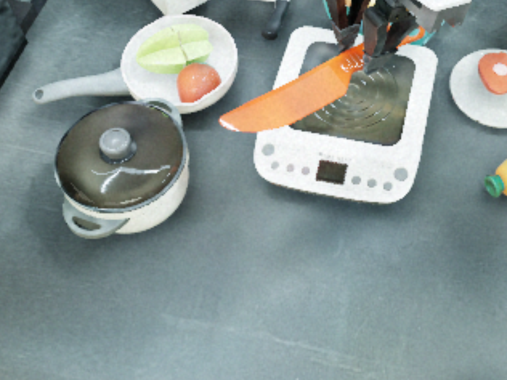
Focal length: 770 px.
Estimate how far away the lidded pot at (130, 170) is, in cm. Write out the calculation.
True span ≈ 11.4 cm
Edges: (54, 157), (186, 157)
Apparent span = 186 - 54 = 132 px
Depth = focal length · true span / apparent span = 770 · 11.4 / 132 = 66.5 cm
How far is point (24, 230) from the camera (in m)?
0.707
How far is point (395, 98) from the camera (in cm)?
75.4
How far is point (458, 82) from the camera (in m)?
0.799
